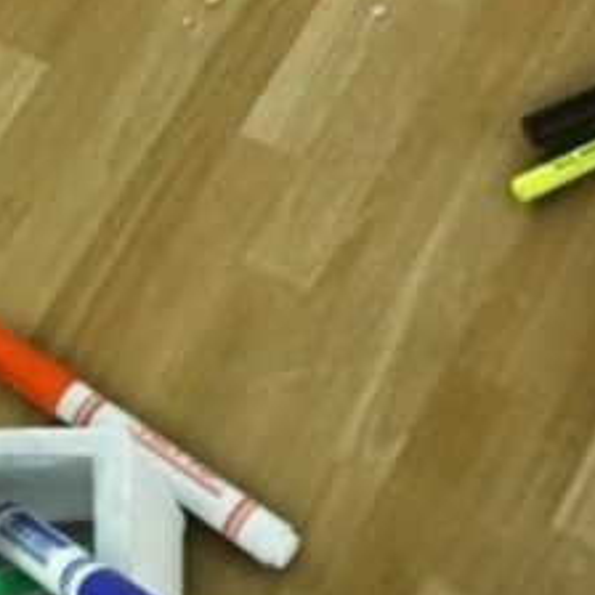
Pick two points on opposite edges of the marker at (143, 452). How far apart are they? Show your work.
Actual span ≈ 9.5 cm
Endpoints: (61, 396), (291, 554)
Span in pixels = sqrt((291 - 61)^2 + (554 - 396)^2) = 279 px
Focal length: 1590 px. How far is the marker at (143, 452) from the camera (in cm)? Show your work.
Distance = focal length * actual span / span in pixels = 1590 * 9.5 / 279 = 54.1 cm
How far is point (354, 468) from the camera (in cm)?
52.9
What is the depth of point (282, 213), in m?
0.57
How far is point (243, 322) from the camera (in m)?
0.56
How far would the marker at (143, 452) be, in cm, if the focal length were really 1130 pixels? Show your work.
Distance = focal length * actual span / span in pixels = 1130 * 9.5 / 279 = 38.5 cm
